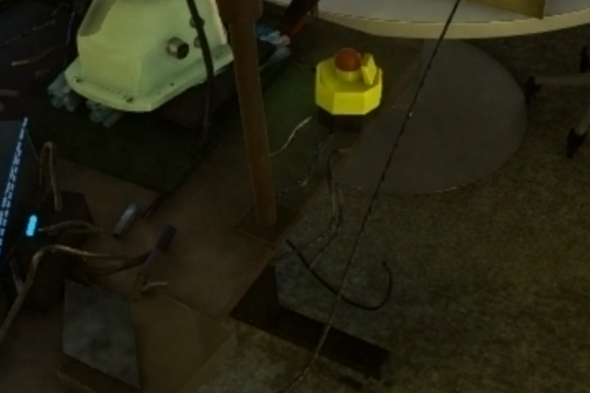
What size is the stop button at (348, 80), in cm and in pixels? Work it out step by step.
Actual span ≈ 10.6 cm
Edge pixels: (345, 132), (350, 48)
Apparent span = √((350 − 345)² + (132 − 48)²) = 84 px
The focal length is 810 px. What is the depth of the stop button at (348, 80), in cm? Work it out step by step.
Depth = focal length × actual span ÷ apparent span = 810 × 10.6 ÷ 84 = 102.2 cm
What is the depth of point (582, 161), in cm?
217.7
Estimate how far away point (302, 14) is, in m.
1.178
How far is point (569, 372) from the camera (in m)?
1.761
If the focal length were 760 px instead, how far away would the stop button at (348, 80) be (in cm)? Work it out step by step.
Depth = focal length × actual span ÷ apparent span = 760 × 10.6 ÷ 84 = 95.9 cm
